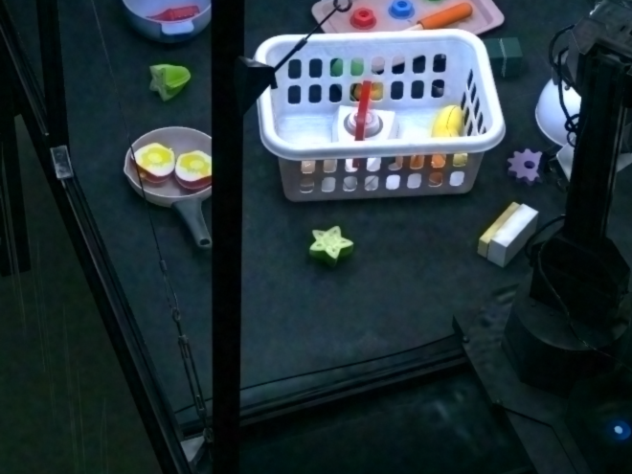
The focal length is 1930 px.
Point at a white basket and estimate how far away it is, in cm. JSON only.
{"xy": [285, 139], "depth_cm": 232.5}
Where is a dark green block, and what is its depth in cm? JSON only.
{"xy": [511, 59], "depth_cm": 240.5}
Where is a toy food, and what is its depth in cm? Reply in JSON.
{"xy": [200, 166], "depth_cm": 225.5}
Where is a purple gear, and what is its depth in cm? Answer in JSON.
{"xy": [532, 177], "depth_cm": 229.4}
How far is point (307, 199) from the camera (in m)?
2.250
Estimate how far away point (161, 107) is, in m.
2.359
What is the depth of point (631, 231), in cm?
225.4
